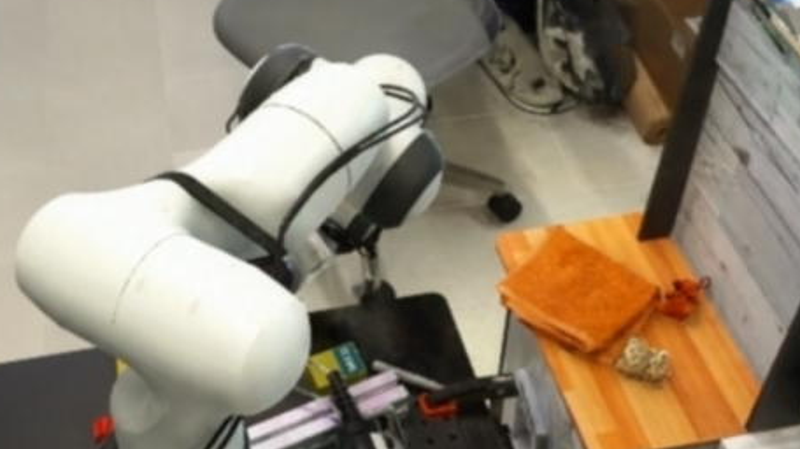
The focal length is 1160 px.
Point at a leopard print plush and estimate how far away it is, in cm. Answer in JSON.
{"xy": [646, 367], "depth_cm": 147.4}
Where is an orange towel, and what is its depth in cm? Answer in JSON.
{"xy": [593, 313], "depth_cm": 154.5}
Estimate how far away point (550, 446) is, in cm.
156.7
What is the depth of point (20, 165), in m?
2.739
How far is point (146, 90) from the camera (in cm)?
293.7
